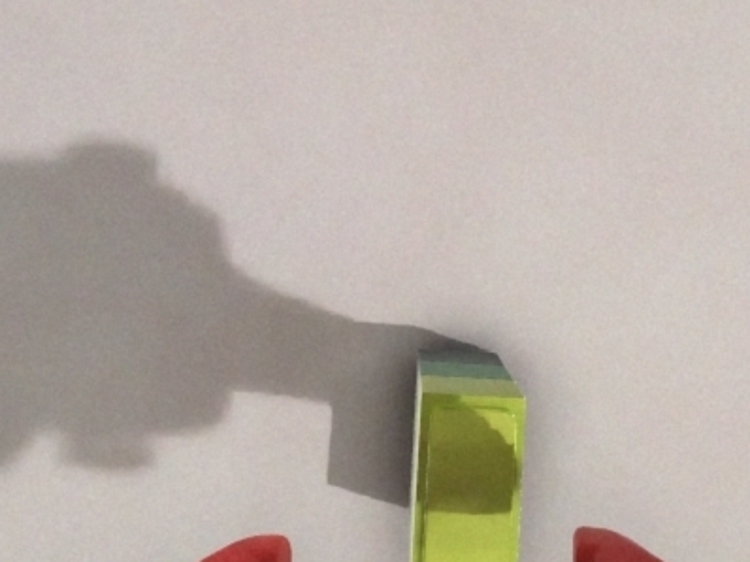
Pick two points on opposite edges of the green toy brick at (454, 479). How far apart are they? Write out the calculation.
True size ≈ 1.7 cm
Opposite edges: (411, 477), (521, 483)
Size in the image = √((521 - 411)² + (483 - 477)²) = 110 px
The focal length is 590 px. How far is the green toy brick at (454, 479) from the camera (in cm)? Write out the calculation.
Depth = focal length · true size / size in the image = 590 · 1.7 / 110 = 9.1 cm
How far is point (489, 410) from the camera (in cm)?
8.8
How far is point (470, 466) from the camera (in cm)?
8.8
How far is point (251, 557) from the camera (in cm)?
6.4
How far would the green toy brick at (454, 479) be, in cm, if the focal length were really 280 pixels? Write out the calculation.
Depth = focal length · true size / size in the image = 280 · 1.7 / 110 = 4.3 cm
